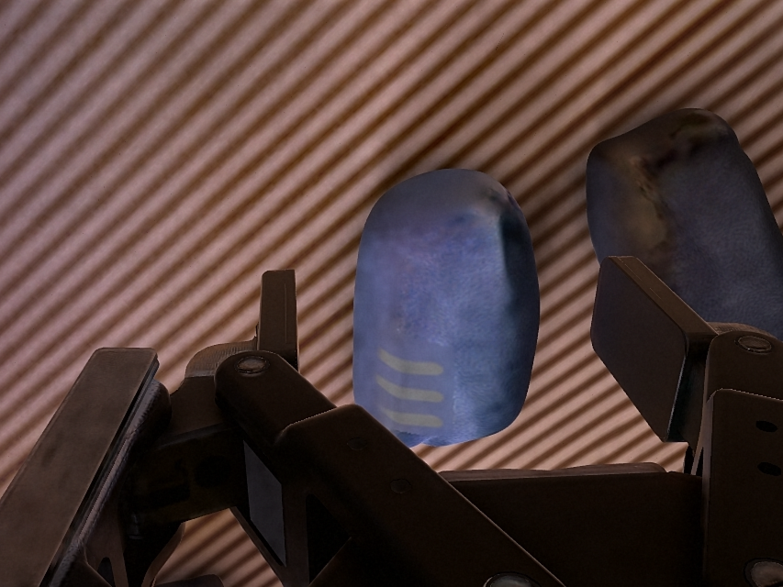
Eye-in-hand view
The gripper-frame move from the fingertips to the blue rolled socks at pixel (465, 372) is two centimetres right, four centimetres down and four centimetres forward.
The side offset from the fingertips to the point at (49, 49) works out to ten centimetres left.
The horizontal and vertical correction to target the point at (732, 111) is ten centimetres right and two centimetres up.
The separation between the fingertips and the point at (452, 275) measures four centimetres.
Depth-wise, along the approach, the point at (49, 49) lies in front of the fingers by eight centimetres.
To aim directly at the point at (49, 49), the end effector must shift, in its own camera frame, up.
